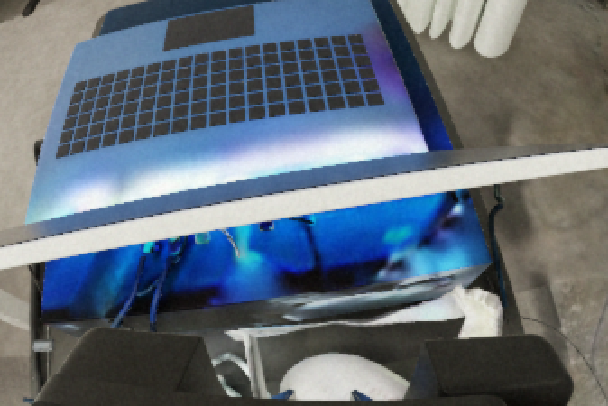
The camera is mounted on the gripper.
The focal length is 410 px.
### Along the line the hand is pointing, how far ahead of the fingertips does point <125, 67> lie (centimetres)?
33.7

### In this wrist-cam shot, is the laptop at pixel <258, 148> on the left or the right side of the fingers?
left

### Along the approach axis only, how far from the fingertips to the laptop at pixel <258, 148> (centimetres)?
24.0

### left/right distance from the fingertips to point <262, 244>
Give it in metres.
left by 0.056

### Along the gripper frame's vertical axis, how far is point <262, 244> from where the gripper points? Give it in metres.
down by 0.037

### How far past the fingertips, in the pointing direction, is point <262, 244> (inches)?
7.7

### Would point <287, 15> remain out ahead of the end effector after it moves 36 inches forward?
nope

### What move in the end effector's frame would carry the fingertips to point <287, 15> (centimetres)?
left by 5.0 / up by 16.1 / forward by 40.0

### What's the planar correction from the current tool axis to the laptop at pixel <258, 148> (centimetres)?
left by 6.2 / up by 3.6

